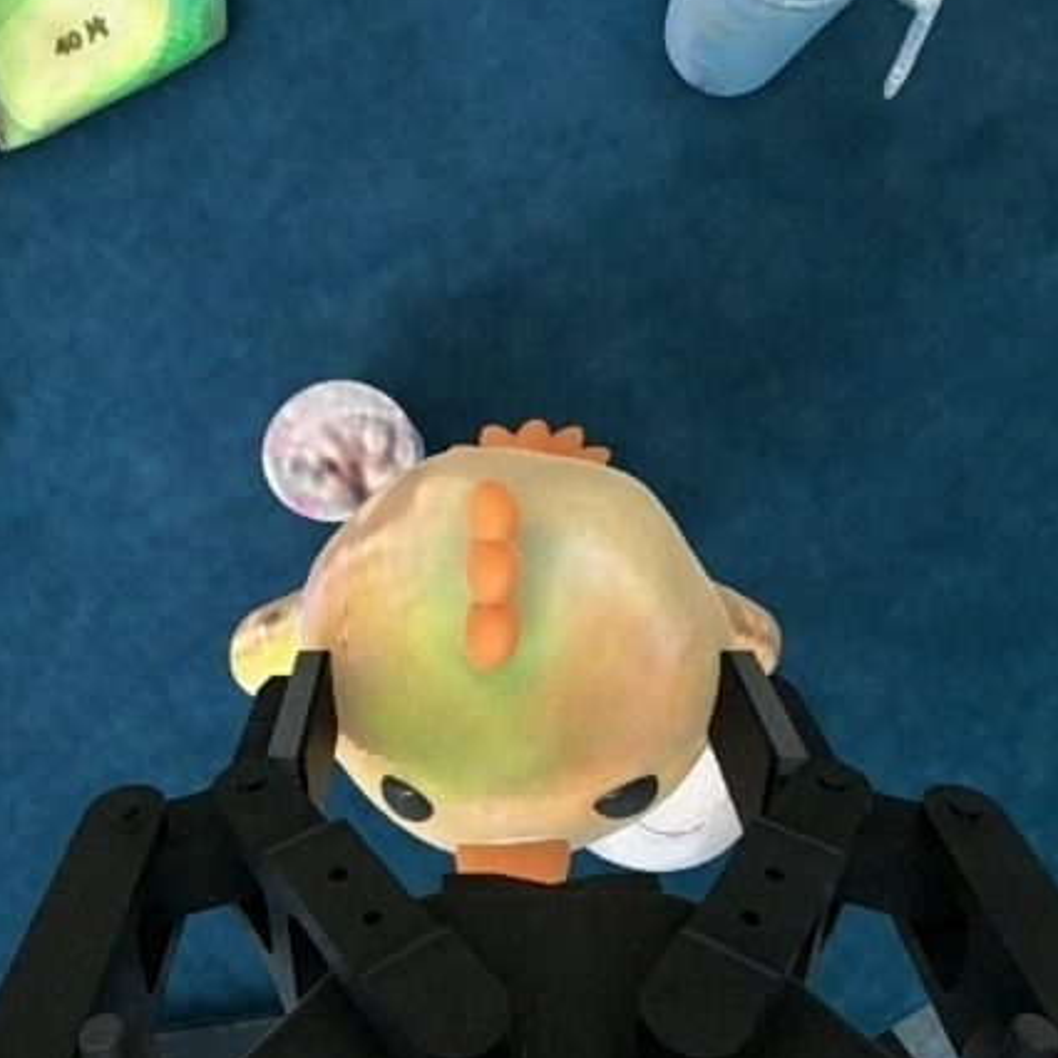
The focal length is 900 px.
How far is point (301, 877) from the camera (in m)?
0.119
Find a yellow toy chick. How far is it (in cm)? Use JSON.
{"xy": [532, 552], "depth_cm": 15.7}
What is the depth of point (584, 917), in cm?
12.1
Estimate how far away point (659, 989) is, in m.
0.101
